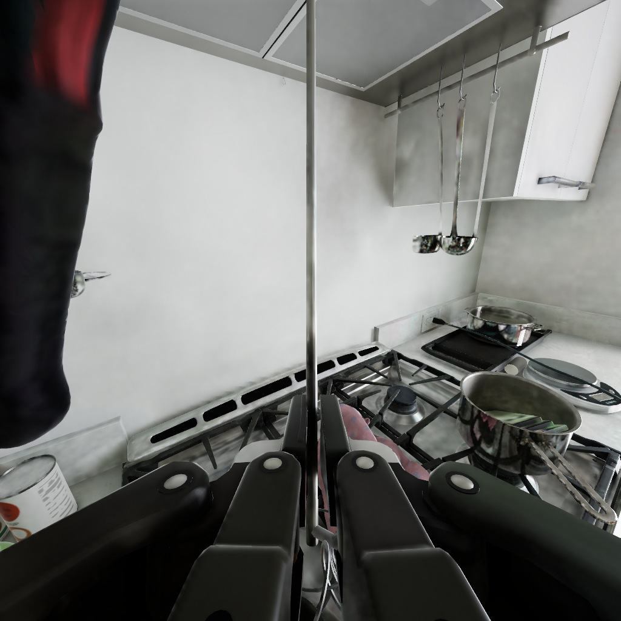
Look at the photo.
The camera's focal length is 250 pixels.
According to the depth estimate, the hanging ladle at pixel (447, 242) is 576 mm from the camera.
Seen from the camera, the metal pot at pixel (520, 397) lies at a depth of 526 mm.
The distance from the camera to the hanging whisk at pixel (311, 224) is 96 mm.
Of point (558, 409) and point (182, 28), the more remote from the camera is point (558, 409).
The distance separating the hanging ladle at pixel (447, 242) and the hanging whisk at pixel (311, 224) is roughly 584 mm.
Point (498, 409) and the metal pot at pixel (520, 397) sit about 53 mm from each other.
